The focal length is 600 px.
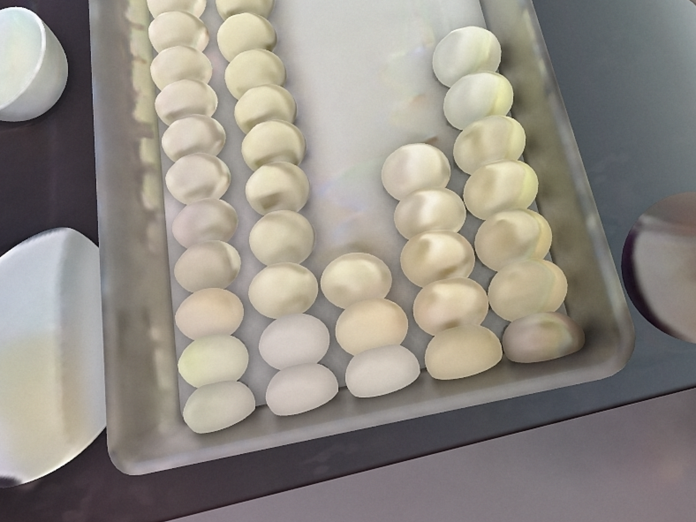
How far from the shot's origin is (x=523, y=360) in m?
0.342

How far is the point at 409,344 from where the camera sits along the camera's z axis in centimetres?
39.1

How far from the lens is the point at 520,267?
35.0 cm

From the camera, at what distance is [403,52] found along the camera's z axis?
44.7 centimetres

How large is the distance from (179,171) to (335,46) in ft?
0.507

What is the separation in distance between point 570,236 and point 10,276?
0.452 meters

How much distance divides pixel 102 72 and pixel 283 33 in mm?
150

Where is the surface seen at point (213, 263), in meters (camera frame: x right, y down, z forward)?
(-0.095, 0.002, 0.435)

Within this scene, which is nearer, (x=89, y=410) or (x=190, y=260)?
(x=190, y=260)

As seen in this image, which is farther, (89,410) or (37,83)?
(37,83)

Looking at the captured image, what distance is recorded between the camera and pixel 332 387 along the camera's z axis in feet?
1.277

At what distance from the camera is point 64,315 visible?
0.501 metres

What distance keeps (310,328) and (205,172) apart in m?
0.149

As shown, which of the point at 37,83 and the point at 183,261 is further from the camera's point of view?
the point at 37,83

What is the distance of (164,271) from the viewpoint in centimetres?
47.3

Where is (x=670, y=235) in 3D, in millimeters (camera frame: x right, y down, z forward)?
(195, -15, 346)

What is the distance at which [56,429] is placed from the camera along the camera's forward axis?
0.474 m
